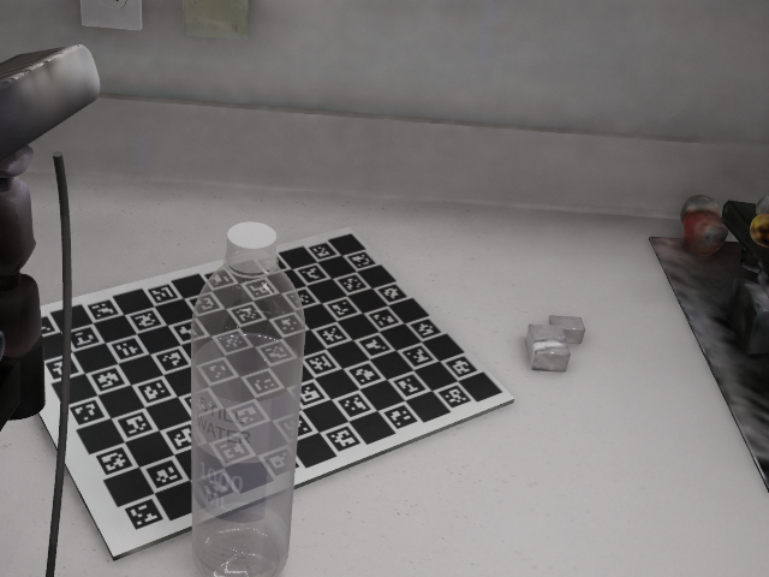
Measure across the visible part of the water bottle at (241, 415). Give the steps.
Real span ≈ 7.0 cm
Endpoints: (191, 415), (299, 415)
Span in pixels = 299 − 191 = 108 px
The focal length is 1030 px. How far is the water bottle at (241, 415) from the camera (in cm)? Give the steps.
Depth = focal length × real span ÷ span in pixels = 1030 × 7.0 ÷ 108 = 66.8 cm
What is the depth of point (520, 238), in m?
1.199
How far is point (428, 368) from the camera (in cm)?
96.9
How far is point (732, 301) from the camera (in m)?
1.090
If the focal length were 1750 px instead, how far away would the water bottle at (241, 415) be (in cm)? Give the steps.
Depth = focal length × real span ÷ span in pixels = 1750 × 7.0 ÷ 108 = 113.4 cm
